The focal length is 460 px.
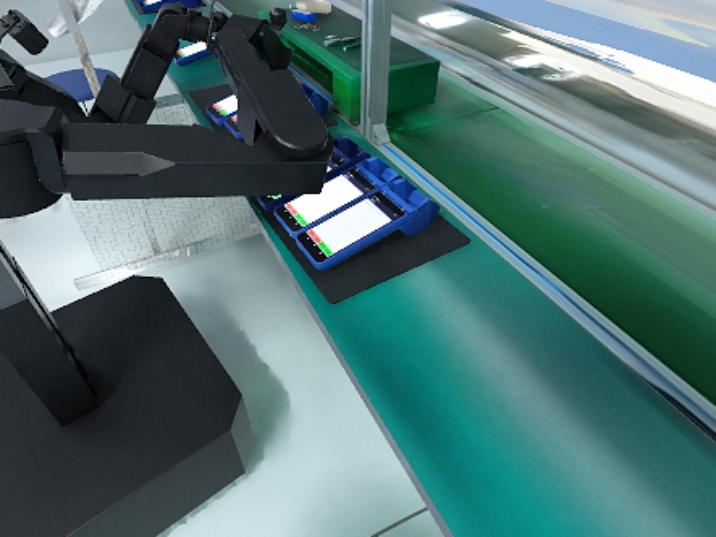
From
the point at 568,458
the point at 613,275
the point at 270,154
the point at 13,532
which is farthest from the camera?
the point at 13,532

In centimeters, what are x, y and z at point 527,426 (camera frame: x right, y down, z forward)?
(18.6, 17.1, 52.2)

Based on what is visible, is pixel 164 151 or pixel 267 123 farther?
pixel 267 123

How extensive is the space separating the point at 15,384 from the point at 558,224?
1222 millimetres

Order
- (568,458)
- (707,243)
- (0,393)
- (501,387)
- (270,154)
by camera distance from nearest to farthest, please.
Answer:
(568,458)
(501,387)
(270,154)
(707,243)
(0,393)

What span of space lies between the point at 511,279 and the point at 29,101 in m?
0.931

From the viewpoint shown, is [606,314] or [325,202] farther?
[325,202]

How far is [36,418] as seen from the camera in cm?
101.7

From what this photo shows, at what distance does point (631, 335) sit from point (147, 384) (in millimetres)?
978

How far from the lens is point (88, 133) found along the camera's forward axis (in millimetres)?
552

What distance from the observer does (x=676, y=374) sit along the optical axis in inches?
22.65

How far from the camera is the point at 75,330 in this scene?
119.2cm

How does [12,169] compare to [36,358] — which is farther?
[36,358]

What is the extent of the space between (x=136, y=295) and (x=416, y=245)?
90.2 centimetres

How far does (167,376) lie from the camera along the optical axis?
1.097 m

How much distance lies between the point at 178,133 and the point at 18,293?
455 millimetres

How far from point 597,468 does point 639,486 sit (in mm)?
38

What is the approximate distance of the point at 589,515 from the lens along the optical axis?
45.8 centimetres

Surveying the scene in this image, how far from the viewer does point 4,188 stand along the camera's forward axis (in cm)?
51.5

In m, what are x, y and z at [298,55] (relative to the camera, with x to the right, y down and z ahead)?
(-0.182, -0.651, 1.383)

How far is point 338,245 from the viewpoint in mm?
688

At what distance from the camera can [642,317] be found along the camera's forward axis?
0.639 m

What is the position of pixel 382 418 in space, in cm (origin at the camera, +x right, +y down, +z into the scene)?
(2.7, 16.5, 52.7)
